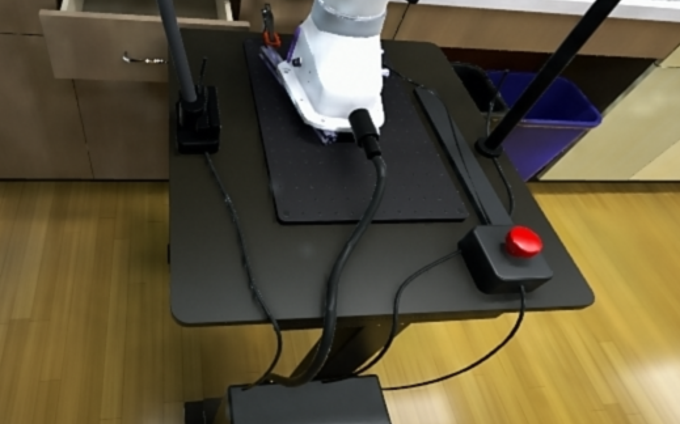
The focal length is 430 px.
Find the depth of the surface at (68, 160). 49.4 in
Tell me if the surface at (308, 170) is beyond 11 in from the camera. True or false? True
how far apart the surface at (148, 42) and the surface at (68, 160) 25.7 in
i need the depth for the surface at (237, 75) 31.6 in
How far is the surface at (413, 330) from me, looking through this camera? 61.2 in
